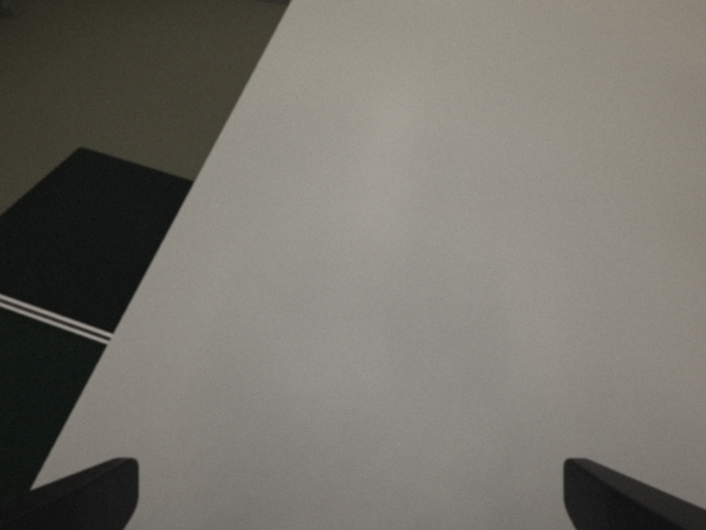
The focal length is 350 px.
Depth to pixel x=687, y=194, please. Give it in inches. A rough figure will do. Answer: Seen from the camera, pixel x=687, y=194 lies at a depth of 13 inches.
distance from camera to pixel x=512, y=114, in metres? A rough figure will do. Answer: The depth of pixel x=512, y=114 is 0.38 metres.
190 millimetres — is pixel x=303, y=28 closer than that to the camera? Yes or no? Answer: No.
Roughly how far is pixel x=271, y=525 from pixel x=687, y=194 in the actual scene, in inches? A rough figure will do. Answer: Pixel x=271, y=525 and pixel x=687, y=194 are 18 inches apart.
